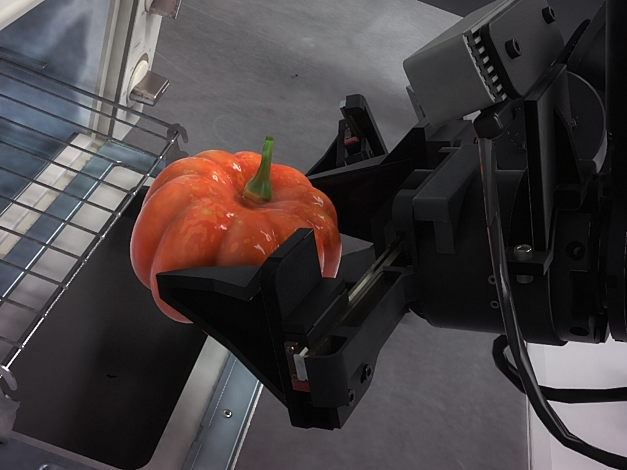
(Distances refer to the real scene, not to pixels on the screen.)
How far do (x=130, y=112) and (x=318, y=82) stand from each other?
33.8 cm

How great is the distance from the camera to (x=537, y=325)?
0.269m

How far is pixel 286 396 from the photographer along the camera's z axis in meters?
0.264

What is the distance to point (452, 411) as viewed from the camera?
1.781 ft

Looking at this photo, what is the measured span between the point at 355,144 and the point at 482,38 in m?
0.278

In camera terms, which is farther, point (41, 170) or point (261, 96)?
point (261, 96)

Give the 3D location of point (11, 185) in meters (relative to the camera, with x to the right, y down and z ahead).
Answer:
(-0.198, -0.033, 0.555)

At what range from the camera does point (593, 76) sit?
1.621ft

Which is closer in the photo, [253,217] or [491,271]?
[491,271]

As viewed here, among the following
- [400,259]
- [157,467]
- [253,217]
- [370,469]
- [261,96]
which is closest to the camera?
[400,259]

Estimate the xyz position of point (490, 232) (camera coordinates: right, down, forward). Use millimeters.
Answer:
(50, -1, 238)

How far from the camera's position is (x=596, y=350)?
63.3 cm

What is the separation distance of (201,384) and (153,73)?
10.36 inches

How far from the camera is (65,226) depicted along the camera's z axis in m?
0.515

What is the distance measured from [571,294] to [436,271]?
43 millimetres

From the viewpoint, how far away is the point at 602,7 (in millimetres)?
491

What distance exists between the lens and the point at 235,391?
0.444 meters

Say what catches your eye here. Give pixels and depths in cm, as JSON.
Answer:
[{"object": "oven wire rack", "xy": [86, 256], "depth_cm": 43.8}]
